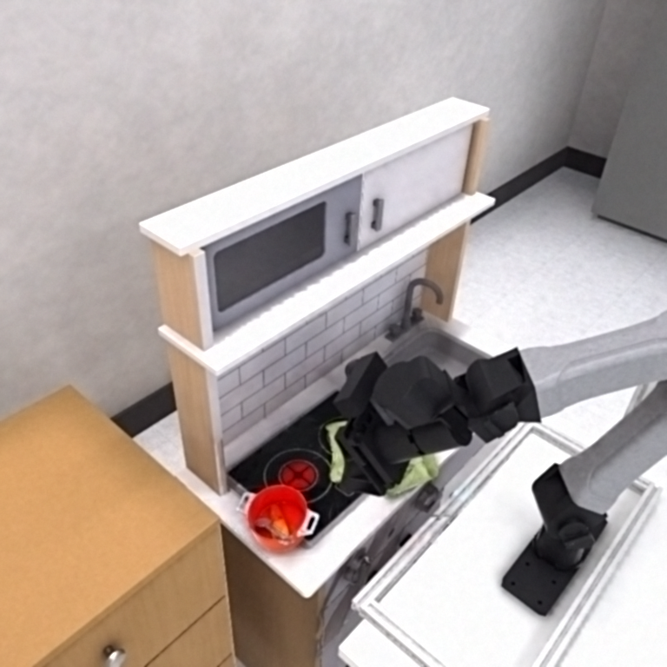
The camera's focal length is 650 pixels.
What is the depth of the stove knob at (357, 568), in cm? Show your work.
Actual span ≈ 5.1 cm
Edge pixels: (353, 584), (363, 550)
Span in pixels = sqrt((363 - 353)^2 + (584 - 550)^2) = 35 px
Depth = focal length * actual span / span in pixels = 650 * 5.1 / 35 = 94.7 cm
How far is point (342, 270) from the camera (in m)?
0.962
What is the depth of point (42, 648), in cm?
65.5
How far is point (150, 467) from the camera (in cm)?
84.0
